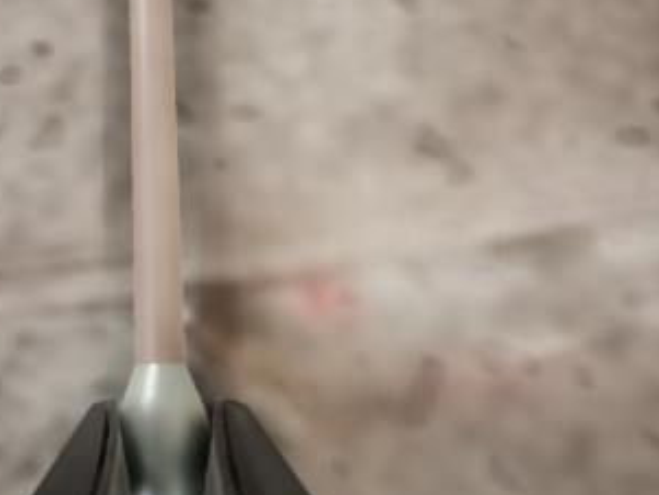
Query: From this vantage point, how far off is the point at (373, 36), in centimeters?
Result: Estimated at 12.4 cm.
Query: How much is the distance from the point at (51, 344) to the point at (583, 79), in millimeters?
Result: About 97 mm apart.
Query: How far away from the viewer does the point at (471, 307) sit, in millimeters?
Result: 118 mm.
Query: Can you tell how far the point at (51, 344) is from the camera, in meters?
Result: About 0.105 m.
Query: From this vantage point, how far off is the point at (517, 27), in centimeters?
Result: Close to 12.9 cm.
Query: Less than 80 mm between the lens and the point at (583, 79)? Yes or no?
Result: No.
